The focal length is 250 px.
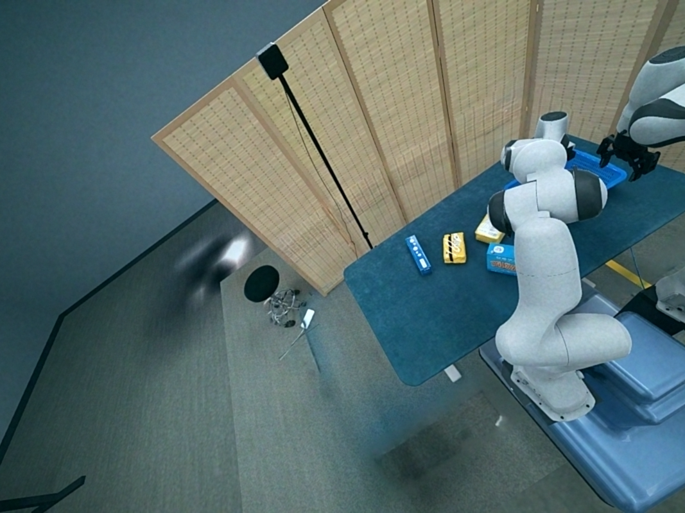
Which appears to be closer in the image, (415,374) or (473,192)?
(415,374)

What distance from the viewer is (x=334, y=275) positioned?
2.325 m

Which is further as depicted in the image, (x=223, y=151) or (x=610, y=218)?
(x=223, y=151)

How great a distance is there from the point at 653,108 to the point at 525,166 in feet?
0.836

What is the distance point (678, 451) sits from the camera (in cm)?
83.0

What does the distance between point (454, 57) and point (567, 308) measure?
1530mm

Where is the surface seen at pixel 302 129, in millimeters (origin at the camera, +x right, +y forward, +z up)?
(-228, 1450, 721)

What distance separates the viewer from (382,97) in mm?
1475

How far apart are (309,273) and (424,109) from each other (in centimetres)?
145.6

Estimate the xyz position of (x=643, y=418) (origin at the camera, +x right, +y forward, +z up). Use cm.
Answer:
(89.3, 72.0, -48.0)

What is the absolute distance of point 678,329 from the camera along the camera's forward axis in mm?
767

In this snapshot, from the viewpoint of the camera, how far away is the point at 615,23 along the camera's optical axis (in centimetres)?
112.6

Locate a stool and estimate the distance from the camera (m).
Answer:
(261, 279), 2.151 m

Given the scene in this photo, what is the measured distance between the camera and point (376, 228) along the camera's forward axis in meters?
2.187

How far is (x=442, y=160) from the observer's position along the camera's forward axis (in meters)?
1.891

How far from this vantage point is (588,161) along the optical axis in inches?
41.27

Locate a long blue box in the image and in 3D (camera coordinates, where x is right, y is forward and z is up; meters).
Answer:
(414, 246), at (0.363, 1.264, 0.051)

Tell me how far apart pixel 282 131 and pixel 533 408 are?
1.813 metres

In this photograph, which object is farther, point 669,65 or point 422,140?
point 422,140

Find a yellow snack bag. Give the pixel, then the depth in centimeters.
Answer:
[456, 245], 116.9 centimeters
